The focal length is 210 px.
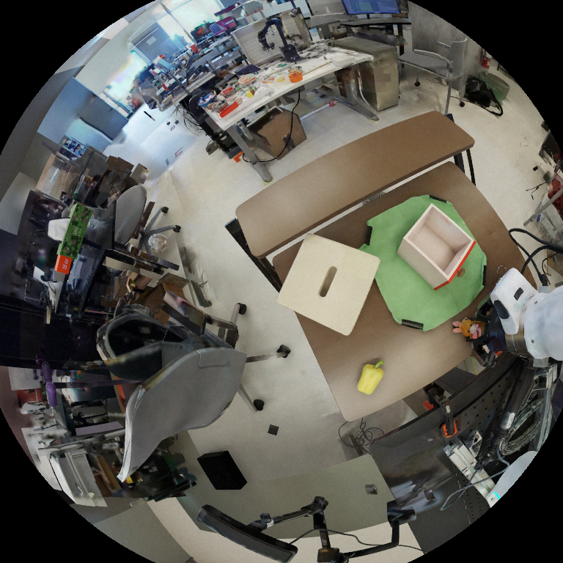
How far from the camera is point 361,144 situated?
1.278 feet

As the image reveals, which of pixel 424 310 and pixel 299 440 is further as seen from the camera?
pixel 299 440

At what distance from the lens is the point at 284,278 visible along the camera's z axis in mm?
525

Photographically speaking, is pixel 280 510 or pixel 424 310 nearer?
pixel 424 310

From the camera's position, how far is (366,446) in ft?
2.953

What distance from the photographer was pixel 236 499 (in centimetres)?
103.9

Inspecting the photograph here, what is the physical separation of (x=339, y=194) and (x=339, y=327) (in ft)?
0.822

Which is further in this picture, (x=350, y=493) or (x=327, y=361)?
(x=350, y=493)

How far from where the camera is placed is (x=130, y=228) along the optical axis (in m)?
1.229

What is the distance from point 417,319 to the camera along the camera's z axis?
0.390m

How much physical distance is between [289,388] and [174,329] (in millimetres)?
756

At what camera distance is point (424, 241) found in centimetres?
41.3

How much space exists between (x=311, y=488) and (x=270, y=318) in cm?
122.7

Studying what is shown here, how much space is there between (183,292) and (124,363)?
3.461 feet

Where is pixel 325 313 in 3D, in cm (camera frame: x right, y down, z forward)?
(7.7, 5.6, 36.2)

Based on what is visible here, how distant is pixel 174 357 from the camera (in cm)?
70.3

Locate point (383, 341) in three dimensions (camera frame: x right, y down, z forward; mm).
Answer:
(221, 129, 411)

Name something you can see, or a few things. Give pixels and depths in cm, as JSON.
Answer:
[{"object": "grey chair", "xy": [204, 385], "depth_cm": 64.5}, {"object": "orange plush toy", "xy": [473, 328], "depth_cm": 30.8}, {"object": "yellow bell pepper", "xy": [369, 384], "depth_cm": 36.7}]
